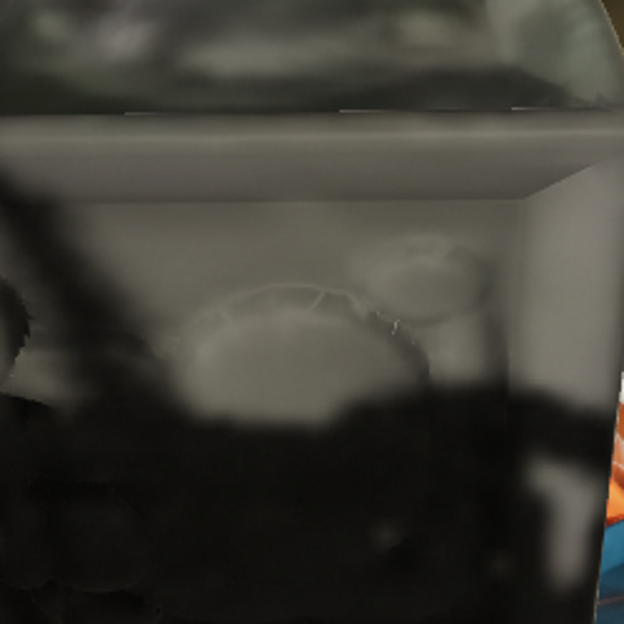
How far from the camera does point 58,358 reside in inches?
4.00

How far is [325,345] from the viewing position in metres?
0.10

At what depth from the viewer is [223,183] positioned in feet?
0.31

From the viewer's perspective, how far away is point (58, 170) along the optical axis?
9.2 cm

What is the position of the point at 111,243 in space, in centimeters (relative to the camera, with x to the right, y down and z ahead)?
(-1.4, -0.5, 9.8)

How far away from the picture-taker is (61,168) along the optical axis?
9.2 centimetres

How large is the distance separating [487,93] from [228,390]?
0.091 ft

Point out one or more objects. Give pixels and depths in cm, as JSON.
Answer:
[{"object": "gray cube", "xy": [353, 325], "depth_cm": 10.1}]

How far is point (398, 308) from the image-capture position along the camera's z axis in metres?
0.10

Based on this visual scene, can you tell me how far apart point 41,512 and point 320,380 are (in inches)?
0.98

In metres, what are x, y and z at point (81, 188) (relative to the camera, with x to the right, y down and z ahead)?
(-0.015, -0.008, 0.094)

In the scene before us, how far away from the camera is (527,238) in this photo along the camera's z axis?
0.319 feet

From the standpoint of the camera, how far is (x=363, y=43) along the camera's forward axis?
10.6 centimetres
